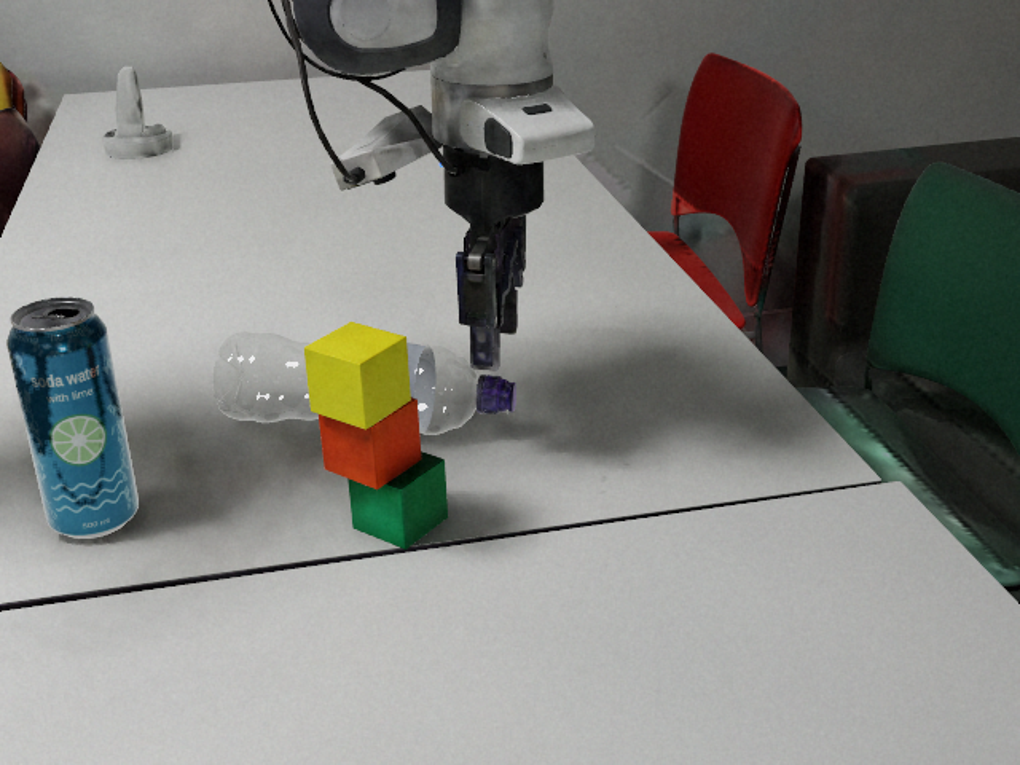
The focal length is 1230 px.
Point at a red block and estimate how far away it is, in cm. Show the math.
Position in the image: (399, 437)
Edge pixels: (323, 456), (420, 438)
Size in pixels = √((420 - 323)² + (456 - 438)²) = 99 px
Actual size ≈ 6.9 cm
Distance from the camera = focal length · actual size / size in pixels = 1230 · 6.9 / 99 = 85.7 cm
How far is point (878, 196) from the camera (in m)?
1.825
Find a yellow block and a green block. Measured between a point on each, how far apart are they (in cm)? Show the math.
Yellow block: pixel (338, 386), depth ≈ 81.1 cm
Green block: pixel (413, 513), depth ≈ 86.0 cm
Gap in the image plane ≈ 10.0 cm
Depth gap = 86.0 - 81.1 = 4.9 cm
Total distance = √(gap in the image plane² + depth gap²) = √(10.0² + 4.9²) = 11.1 cm
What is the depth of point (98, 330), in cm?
83.3
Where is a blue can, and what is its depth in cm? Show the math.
Position in the image: (56, 332)
Edge pixels: (48, 298), (101, 536)
Size in pixels = √((101 - 48)² + (536 - 298)²) = 244 px
Actual size ≈ 17.3 cm
Distance from the camera = focal length · actual size / size in pixels = 1230 · 17.3 / 244 = 87.2 cm
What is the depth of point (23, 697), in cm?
73.5
